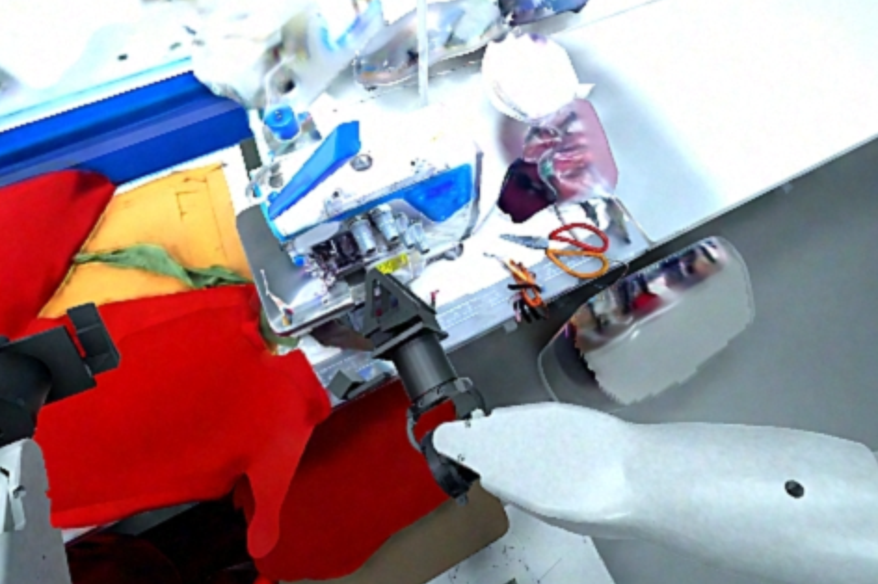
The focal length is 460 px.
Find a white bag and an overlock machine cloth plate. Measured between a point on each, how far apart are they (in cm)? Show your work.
White bag: at (527, 79), depth ≈ 76.1 cm
Overlock machine cloth plate: at (298, 285), depth ≈ 64.9 cm
Gap in the image plane ≈ 47.8 cm
Depth gap = 76.1 − 64.9 = 11.2 cm
Total distance = √(gap in the image plane² + depth gap²) = √(47.8² + 11.2²) = 49.1 cm
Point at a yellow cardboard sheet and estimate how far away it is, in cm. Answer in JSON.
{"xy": [199, 222], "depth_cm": 80.0}
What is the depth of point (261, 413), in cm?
63.3
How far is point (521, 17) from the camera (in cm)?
93.4
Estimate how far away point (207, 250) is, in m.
0.774
